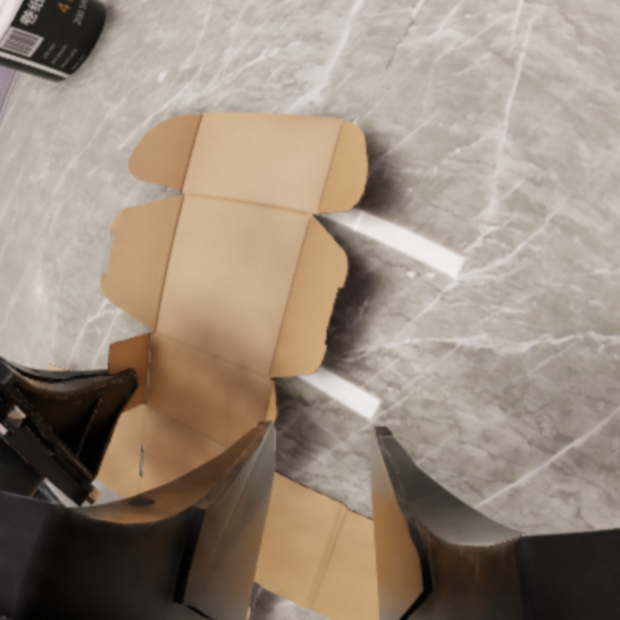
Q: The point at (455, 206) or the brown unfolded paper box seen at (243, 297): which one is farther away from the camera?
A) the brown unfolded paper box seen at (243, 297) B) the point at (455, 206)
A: A
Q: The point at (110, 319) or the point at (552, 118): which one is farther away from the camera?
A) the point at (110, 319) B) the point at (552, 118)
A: A
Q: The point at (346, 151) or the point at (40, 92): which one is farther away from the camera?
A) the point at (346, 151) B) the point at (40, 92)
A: B
